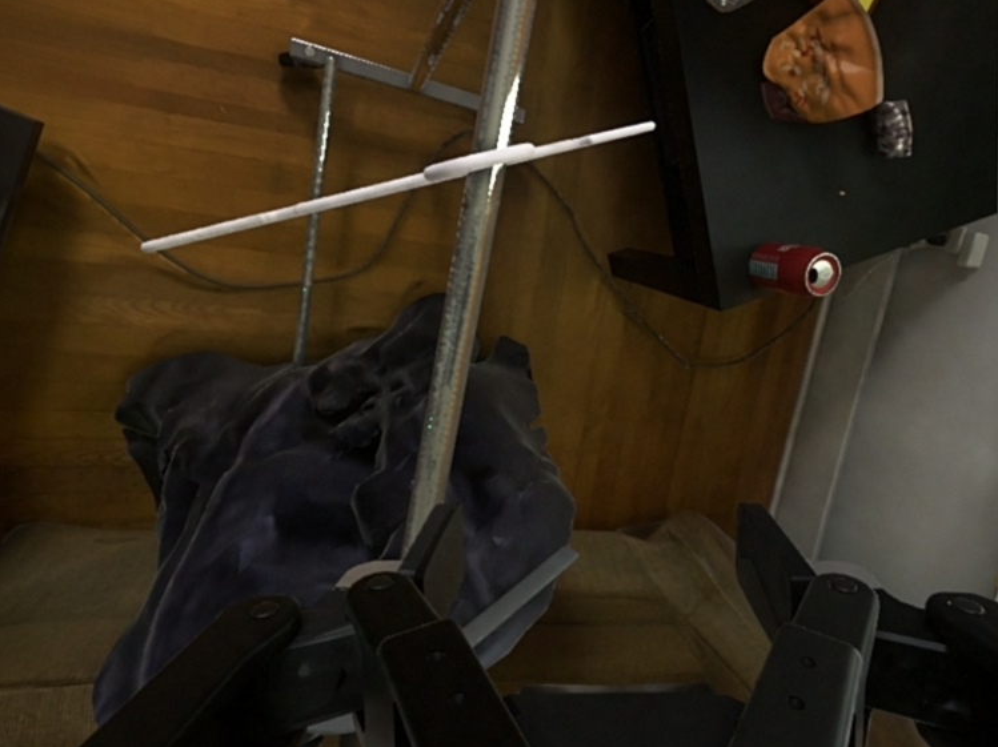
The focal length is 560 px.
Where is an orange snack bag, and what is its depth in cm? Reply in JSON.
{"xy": [817, 67], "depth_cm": 71.3}
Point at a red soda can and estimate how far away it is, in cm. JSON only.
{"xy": [792, 270], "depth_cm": 72.0}
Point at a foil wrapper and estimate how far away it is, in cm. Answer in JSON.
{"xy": [886, 137], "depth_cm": 79.5}
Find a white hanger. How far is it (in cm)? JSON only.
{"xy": [481, 161], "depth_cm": 25.0}
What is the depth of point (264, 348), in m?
1.041
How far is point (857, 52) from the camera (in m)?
0.682
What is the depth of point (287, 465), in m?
0.660
